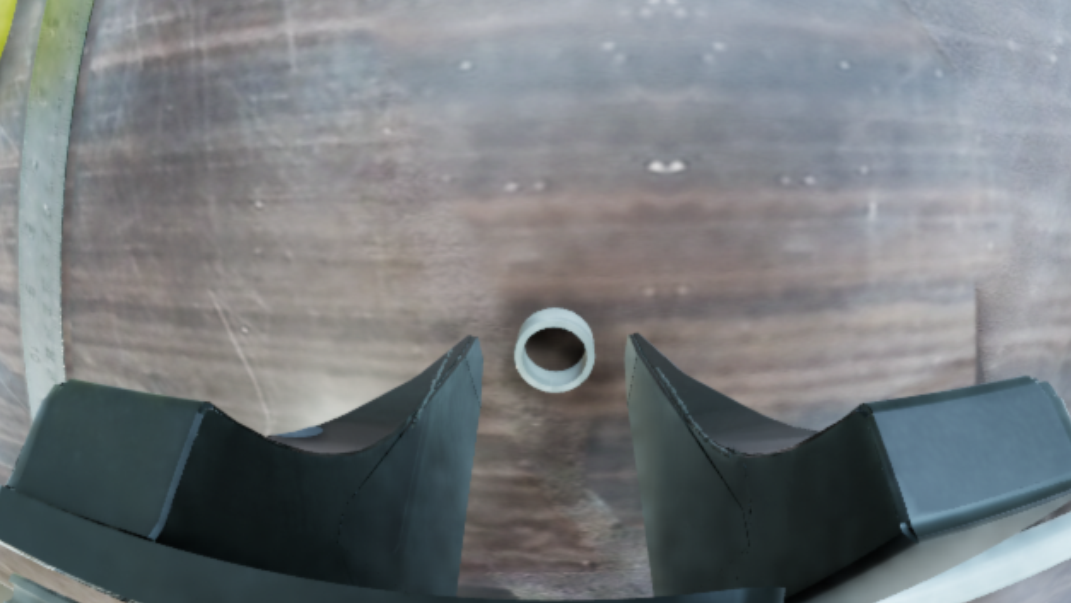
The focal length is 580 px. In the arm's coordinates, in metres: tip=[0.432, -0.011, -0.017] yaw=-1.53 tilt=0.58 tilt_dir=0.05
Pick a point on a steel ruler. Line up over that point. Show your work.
Steel ruler: at (45, 199)
Spot straight below the gripper: (551, 324)
Gap right in the image: about -0.184 m
Gap up in the image: about 0.035 m
Image right, in the arm's axes = (cos(yaw), sin(yaw)) = (cos(-1.53), sin(-1.53)) = (0.041, -0.999)
Image up, in the arm's axes = (-sin(yaw), cos(yaw)) = (0.999, 0.041)
Move = gap right * image right + gap up * image up = -0.184 * (0.041, -0.999) + 0.035 * (0.999, 0.041) = (0.027, 0.185) m
Target = tip + move = (0.432, -0.011) + (0.027, 0.185) = (0.459, 0.174) m
Distance to move = sqrt(0.027^2 + 0.185^2) = 0.187 m
Lined up already (within 0.02 m)? 0.187 >= 0.02, so no
